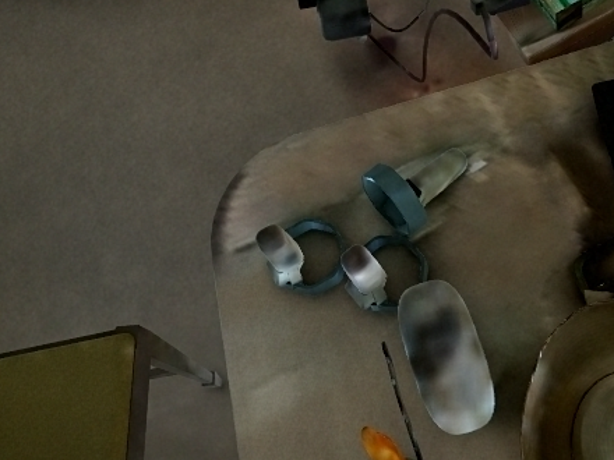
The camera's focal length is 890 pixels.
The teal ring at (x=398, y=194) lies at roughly 3.4 ft from the camera.
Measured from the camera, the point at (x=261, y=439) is 3.5 ft away.
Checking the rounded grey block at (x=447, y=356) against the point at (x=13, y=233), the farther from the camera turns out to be the point at (x=13, y=233).
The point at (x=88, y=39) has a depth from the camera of 7.8 ft.
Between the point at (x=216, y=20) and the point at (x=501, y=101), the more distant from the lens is the point at (x=216, y=20).
